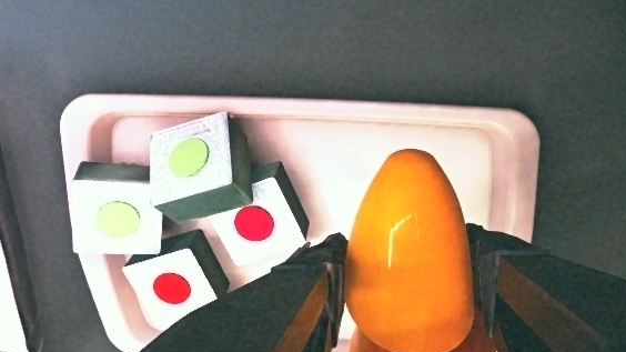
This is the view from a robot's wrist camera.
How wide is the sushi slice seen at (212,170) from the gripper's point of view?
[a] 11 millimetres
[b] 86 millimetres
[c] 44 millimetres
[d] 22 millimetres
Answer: c
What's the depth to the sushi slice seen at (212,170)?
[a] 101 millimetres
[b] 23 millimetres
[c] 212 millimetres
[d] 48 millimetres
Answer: c
